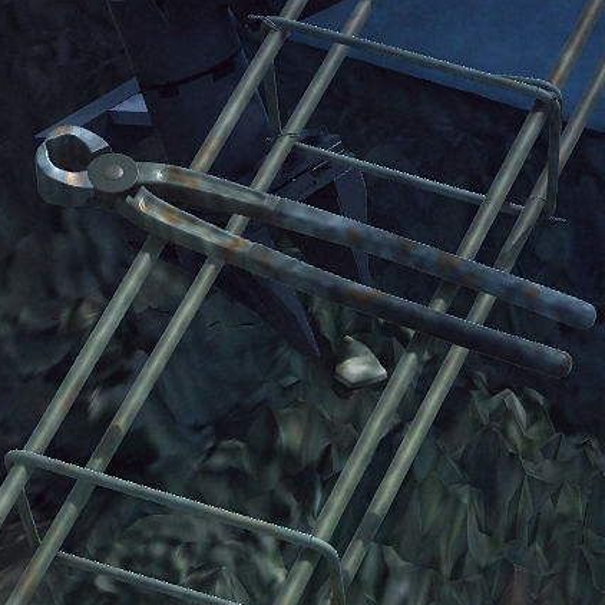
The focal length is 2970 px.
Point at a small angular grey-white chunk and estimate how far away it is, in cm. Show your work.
Location: (350, 367)
Edges: (336, 355), (384, 379)
Size in the image = sqrt((384 - 336)**2 + (379 - 355)**2) = 54 px
True size ~ 2.8 cm
Depth = focal length * true size / size in the image = 2970 * 2.8 / 54 = 154.0 cm
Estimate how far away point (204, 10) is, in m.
1.465
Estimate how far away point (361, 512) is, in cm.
151.3
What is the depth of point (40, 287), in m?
1.638
